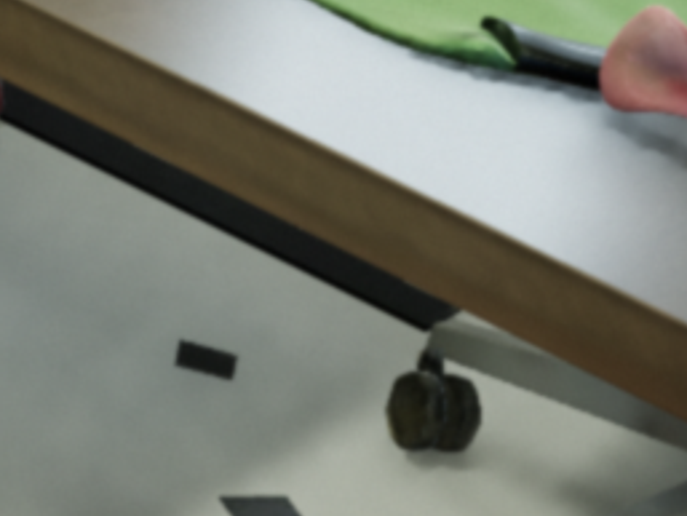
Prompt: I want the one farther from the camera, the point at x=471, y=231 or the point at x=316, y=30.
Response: point at x=316, y=30

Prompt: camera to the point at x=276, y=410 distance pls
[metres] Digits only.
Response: 1.99

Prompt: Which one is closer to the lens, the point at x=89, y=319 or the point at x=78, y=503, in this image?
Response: point at x=78, y=503

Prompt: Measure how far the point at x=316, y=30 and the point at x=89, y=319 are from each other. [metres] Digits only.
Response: 1.56

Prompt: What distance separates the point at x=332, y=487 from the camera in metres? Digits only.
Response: 1.90

